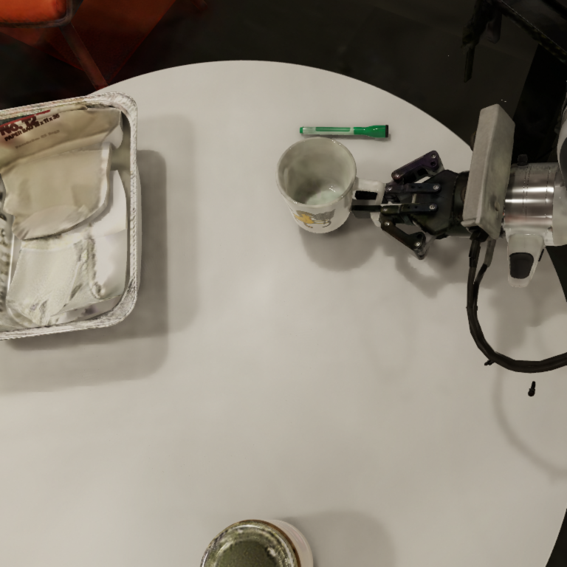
camera-to-point (x=102, y=78) distance (cm)	163.1
dist the small whitish packet at (x=94, y=274) to point (x=458, y=300) (cm)	45.7
3D dist the white mug at (x=325, y=186) to the beige packet at (x=54, y=162) (cm)	37.8
more distant of the white mug at (x=325, y=186) / point (x=476, y=532)	white mug at (x=325, y=186)
the beige packet at (x=54, y=162) depth (cm)	83.6
